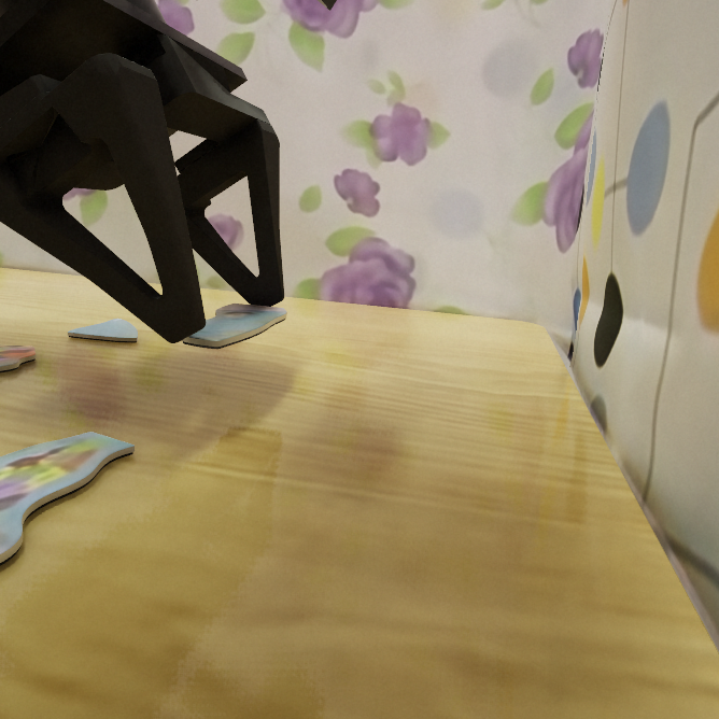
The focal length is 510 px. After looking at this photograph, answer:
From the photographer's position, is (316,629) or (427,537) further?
(427,537)

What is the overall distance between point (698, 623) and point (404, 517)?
0.066 meters

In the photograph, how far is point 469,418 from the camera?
0.676ft

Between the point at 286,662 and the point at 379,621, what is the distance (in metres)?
0.019

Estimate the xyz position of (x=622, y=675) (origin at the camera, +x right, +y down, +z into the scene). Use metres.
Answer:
(0.047, 0.056, 0.092)

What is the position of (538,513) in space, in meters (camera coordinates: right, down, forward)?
(0.049, 0.042, 0.141)

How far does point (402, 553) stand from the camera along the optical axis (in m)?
0.121

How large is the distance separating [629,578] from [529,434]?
8.0 cm

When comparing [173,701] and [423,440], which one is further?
[423,440]

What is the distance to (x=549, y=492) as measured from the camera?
0.153m

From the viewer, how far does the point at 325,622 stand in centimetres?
9.9

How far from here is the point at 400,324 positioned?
378mm

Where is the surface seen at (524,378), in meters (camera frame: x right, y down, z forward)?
(0.086, 0.010, 0.265)

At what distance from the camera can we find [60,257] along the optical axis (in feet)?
0.532

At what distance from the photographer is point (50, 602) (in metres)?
0.100

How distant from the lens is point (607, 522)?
0.139 m

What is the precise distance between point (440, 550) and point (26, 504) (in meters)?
0.100

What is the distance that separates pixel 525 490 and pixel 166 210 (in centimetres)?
13.5

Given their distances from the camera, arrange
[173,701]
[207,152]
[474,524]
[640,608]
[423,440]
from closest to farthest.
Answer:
[173,701] < [640,608] < [474,524] < [423,440] < [207,152]

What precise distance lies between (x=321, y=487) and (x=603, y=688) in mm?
81

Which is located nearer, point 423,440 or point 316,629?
point 316,629

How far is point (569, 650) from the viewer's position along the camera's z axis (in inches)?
3.80

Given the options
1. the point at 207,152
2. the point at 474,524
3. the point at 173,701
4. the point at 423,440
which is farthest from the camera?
the point at 207,152
